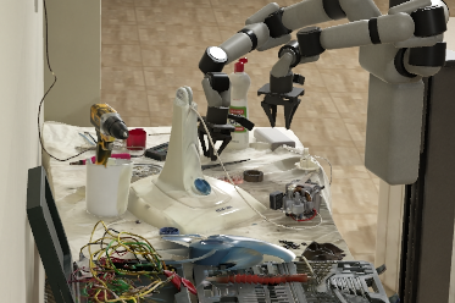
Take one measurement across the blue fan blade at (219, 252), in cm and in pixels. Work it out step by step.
Physical size ≈ 29.8 cm
Edge pixels: (161, 252), (292, 252)
Apparent size = 292 - 161 = 131 px
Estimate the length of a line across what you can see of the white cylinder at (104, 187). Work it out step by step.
Physical size ≈ 10.5 cm
Edge pixels: (85, 187), (129, 187)
Apparent size = 129 - 85 = 44 px
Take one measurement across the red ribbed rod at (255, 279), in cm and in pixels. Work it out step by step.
Physical size ≈ 24.0 cm
Edge pixels: (206, 279), (315, 279)
Apparent size = 315 - 206 = 109 px
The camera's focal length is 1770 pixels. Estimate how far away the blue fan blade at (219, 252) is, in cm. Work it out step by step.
Distance = focal length · physical size / apparent size = 1770 · 29.8 / 131 = 402.6 cm
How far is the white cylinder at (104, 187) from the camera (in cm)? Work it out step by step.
Distance = focal length · physical size / apparent size = 1770 · 10.5 / 44 = 422.4 cm
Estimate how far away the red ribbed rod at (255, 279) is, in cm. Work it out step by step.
Distance = focal length · physical size / apparent size = 1770 · 24.0 / 109 = 389.7 cm
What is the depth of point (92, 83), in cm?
577.7
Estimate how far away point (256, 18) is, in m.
4.812
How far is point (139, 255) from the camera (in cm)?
405.9
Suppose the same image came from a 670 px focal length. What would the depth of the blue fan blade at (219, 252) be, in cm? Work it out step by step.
Distance = focal length · physical size / apparent size = 670 · 29.8 / 131 = 152.4 cm
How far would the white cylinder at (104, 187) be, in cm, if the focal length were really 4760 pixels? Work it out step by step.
Distance = focal length · physical size / apparent size = 4760 · 10.5 / 44 = 1135.9 cm
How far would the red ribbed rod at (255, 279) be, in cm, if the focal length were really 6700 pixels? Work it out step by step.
Distance = focal length · physical size / apparent size = 6700 · 24.0 / 109 = 1475.2 cm
